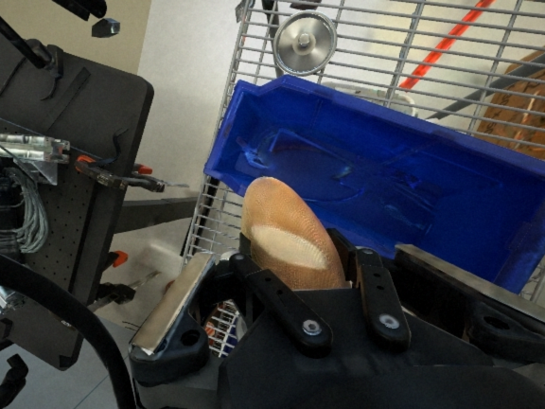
In this picture, how far from the camera is the silver pan lid @ (295,35)? Answer: From the viewpoint of this photo, the silver pan lid @ (295,35) is 35.1 cm away.
Distance from camera: which is greater, the spot at pixel (310,160) or the spot at pixel (176,371)? Answer: Between the spot at pixel (310,160) and the spot at pixel (176,371), the object deeper in the scene is the spot at pixel (310,160).
What distance is the spot at pixel (365,171) from the camera at? Answer: The spot at pixel (365,171) sits 35.5 cm from the camera.
